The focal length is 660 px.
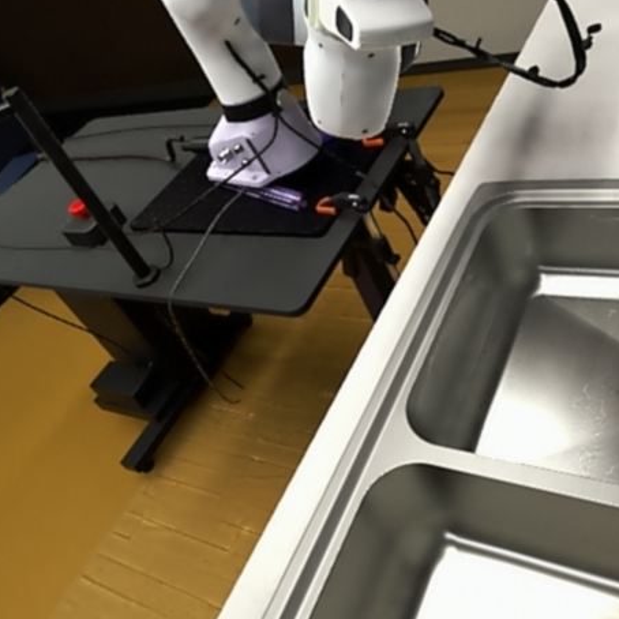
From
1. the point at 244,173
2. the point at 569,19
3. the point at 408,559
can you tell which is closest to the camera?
the point at 569,19

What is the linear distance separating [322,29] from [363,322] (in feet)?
5.269

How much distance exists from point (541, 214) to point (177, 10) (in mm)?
565

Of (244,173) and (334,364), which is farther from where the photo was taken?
(334,364)

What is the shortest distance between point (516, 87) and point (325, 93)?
60.2 centimetres

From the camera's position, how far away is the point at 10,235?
1.513 meters

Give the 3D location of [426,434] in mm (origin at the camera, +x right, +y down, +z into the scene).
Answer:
(129, 135, 736)

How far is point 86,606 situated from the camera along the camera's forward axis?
5.920ft

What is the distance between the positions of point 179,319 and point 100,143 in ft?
2.005

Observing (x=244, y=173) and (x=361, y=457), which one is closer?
(x=361, y=457)

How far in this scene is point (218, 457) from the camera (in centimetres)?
195.8

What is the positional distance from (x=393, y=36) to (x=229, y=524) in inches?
60.45

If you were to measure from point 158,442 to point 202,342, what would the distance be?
32.2cm

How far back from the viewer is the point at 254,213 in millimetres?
1144

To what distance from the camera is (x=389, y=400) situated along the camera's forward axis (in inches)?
27.77

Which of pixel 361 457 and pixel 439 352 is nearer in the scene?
pixel 361 457

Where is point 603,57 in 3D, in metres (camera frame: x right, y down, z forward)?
(0.481, -0.411, 1.002)

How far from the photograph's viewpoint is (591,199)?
2.597 feet

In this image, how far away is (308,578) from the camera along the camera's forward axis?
61.2cm

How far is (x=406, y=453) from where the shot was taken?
65.7 cm

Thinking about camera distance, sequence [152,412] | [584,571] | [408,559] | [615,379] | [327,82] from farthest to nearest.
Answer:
[152,412], [615,379], [408,559], [584,571], [327,82]

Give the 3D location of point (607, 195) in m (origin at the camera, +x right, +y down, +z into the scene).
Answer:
(0.370, -0.140, 0.780)

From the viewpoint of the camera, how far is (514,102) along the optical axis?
3.320 feet
